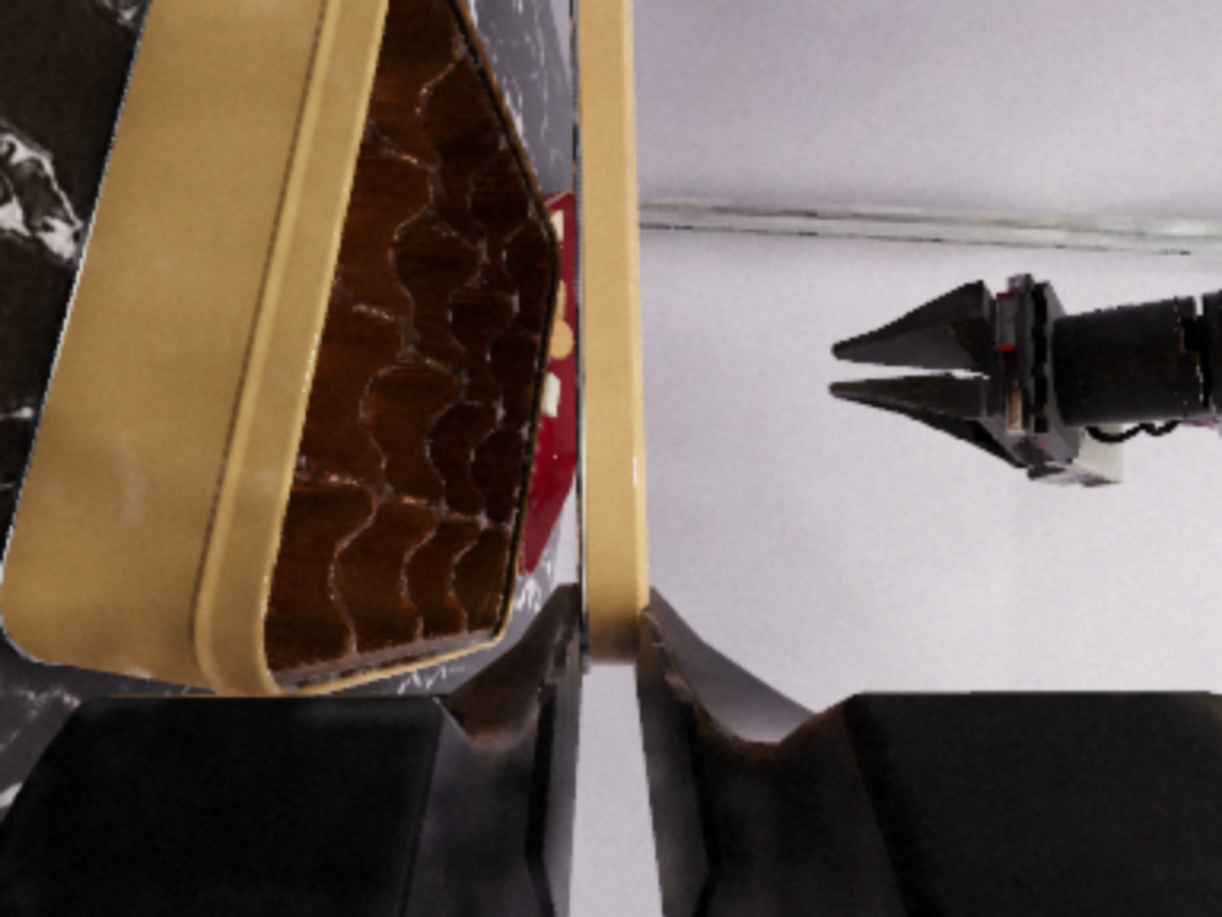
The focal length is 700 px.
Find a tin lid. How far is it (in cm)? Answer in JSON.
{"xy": [603, 421], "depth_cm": 13.1}
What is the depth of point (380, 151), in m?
0.178
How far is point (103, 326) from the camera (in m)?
0.145
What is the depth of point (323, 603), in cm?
17.4
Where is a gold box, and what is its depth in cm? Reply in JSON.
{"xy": [103, 476], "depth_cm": 13.9}
